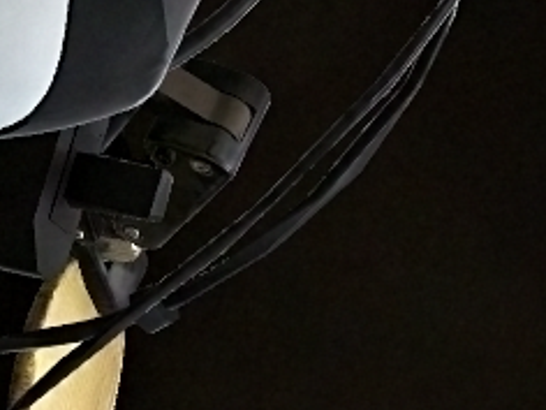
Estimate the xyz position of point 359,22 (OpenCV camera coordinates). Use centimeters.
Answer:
(2.5, -5.2, 95.5)

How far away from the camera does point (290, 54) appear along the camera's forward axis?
0.953 metres

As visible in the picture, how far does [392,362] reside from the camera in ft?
3.114

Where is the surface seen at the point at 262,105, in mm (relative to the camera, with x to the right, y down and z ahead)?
(-3, -25, 840)

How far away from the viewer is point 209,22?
0.772m

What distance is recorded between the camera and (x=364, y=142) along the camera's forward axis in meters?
0.690

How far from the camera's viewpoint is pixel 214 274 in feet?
2.312

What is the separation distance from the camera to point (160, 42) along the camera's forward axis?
2.004 feet

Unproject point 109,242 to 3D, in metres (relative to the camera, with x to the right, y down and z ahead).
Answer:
(-0.043, 0.010, 0.891)

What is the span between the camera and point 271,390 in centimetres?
94.6

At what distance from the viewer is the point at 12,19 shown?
59.5 cm

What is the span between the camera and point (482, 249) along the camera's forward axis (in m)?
0.953
